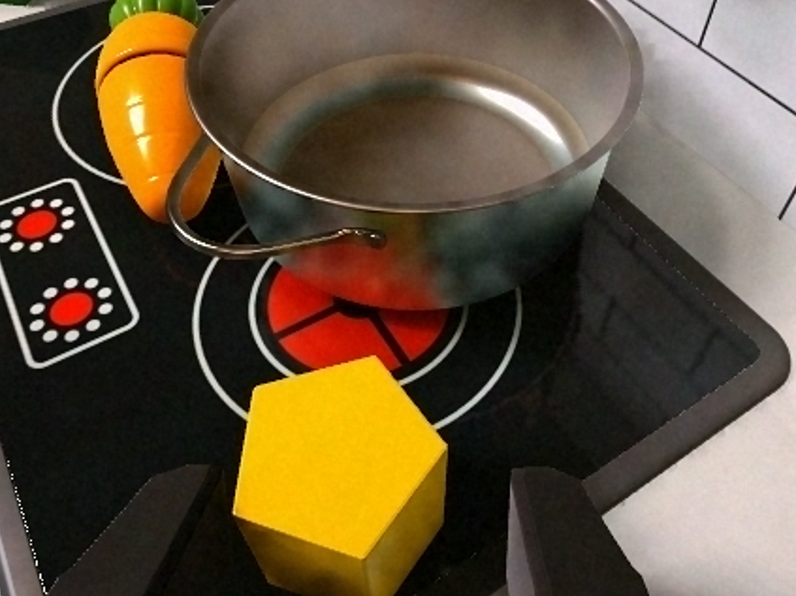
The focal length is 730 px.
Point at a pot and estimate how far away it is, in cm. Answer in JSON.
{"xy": [373, 66], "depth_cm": 26.2}
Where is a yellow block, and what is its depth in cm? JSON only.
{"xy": [366, 516], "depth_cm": 12.6}
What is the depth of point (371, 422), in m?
0.137
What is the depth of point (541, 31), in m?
0.237
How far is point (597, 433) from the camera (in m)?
0.180
